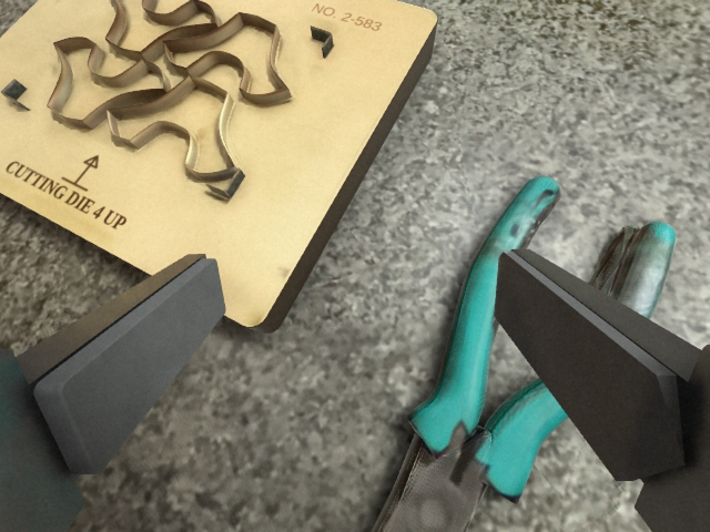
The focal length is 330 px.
Operator: I'd like to know the distance between the bent metal strip at pixel [229, 193] and the teal handled diagonal cutters at pixel [443, 423].
(1) 5.4 centimeters
(2) 11.7 centimeters
Robot: 2
Operator: Which one is closer up, the teal handled diagonal cutters at pixel [443, 423] or the bent metal strip at pixel [229, 193]?
(1) the bent metal strip
(2) the teal handled diagonal cutters
Robot: 2
Operator: What's the straight distance from the spot at [430, 157] over to the spot at [647, 495]?
(1) 6.3 centimeters
(2) 14.2 centimeters
(3) 21.3 centimeters
(4) 9.5 centimeters
Robot: 2
Operator: What distance is the spot at [430, 157] from the camera at?
(1) 15.7 centimeters
(2) 8.2 centimeters
Robot: 1
Operator: How far does the spot at [155, 84] lie from the point of view of this shot?
(1) 6.7 centimeters
(2) 10.2 centimeters
(3) 15.6 centimeters
Robot: 3
Operator: Give me the depth of the spot at [66, 235].
(1) 34.5 centimeters
(2) 15.8 centimeters
(3) 75.2 centimeters
Robot: 2
Operator: Please tell me whether the spot at [162, 436] or the spot at [77, 132] is farther from the camera.
(1) the spot at [162, 436]
(2) the spot at [77, 132]
Robot: 2
Operator: What distance separates the spot at [647, 495] from the camera?
(1) 2.2 centimeters
(2) 3.9 centimeters
(3) 6.8 centimeters
(4) 1.3 centimeters
Robot: 2
